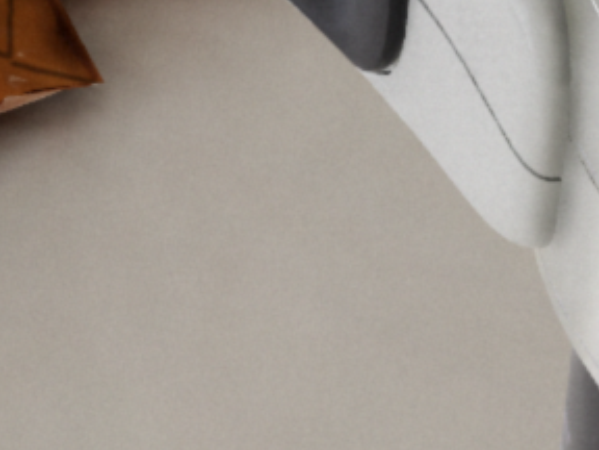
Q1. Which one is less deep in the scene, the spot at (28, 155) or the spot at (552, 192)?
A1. The spot at (552, 192).

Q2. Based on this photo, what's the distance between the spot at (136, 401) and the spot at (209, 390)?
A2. Approx. 1.5 centimetres.

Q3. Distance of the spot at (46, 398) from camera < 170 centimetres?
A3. Yes.

